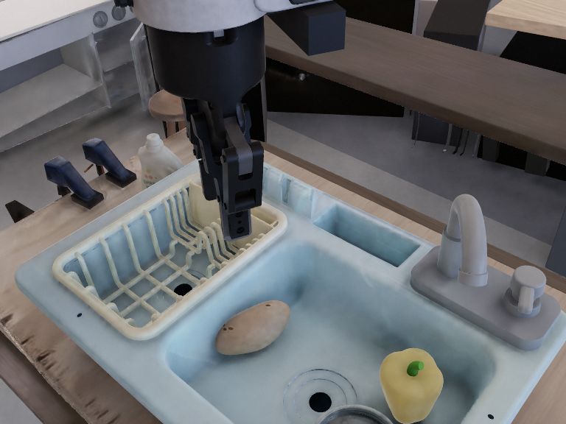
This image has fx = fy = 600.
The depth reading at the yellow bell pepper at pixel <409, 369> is 432 mm.
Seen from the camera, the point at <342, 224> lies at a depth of 587 mm.
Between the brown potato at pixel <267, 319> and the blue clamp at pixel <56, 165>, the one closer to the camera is the brown potato.
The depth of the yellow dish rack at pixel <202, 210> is 606 mm.
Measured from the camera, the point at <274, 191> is 585 mm away.
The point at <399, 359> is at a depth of 441 mm.
